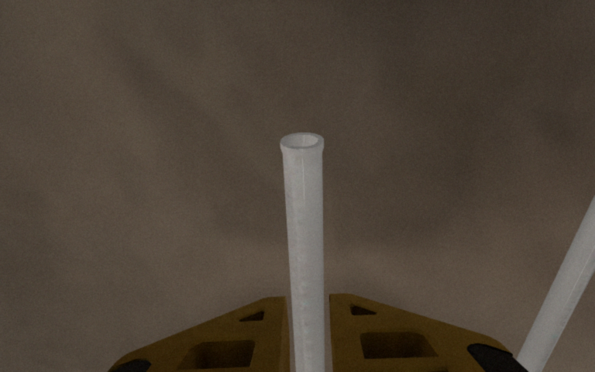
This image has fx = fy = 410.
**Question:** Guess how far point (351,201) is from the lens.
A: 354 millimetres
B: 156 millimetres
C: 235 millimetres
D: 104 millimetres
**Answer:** D

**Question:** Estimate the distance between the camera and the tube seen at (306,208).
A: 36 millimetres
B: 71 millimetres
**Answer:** B

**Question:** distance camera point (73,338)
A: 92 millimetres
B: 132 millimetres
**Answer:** B

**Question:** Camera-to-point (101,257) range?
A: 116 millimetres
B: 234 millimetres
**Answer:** A

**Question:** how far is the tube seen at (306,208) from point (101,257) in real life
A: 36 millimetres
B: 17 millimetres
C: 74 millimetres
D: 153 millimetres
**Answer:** C

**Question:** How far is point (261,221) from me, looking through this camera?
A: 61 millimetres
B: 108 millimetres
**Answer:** B

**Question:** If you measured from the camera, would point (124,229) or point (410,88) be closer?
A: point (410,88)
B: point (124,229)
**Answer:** A

